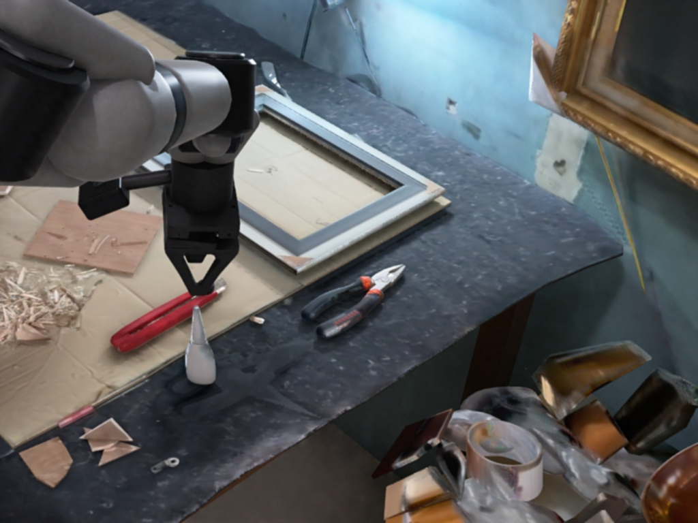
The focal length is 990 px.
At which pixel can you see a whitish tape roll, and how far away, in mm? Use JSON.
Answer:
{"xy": [512, 479], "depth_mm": 1057}

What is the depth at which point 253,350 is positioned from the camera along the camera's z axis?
1.117m

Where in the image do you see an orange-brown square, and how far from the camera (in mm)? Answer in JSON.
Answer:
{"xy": [596, 424], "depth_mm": 1201}

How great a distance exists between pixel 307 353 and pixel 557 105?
0.494 meters

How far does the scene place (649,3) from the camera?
1204 millimetres

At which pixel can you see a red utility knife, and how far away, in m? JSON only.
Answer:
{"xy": [179, 304], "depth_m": 1.144}

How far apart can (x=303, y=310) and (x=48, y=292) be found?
0.970 feet

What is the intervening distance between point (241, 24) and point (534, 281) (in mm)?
820

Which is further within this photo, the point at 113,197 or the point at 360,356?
the point at 360,356

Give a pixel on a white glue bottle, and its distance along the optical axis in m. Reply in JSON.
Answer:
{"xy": [203, 360], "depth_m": 1.038}

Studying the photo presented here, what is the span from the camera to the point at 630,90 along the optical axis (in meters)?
1.272

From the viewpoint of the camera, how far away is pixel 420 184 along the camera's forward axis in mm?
1388

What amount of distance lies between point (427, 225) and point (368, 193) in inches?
3.98

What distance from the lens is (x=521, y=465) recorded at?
1059mm

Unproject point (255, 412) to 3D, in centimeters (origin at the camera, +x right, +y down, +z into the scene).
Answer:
(-9.9, 15.9, 104.1)

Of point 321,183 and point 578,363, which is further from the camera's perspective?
point 321,183

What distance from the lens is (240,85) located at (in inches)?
29.66

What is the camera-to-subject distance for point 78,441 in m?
0.983

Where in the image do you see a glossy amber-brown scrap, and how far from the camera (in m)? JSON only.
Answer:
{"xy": [609, 359], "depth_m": 1.199}

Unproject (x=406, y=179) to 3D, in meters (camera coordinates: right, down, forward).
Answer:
(0.081, -0.116, 1.395)

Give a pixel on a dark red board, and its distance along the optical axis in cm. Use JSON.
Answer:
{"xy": [405, 449], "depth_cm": 109.8}

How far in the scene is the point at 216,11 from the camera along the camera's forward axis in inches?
72.23

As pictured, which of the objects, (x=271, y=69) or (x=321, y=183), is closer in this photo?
(x=321, y=183)
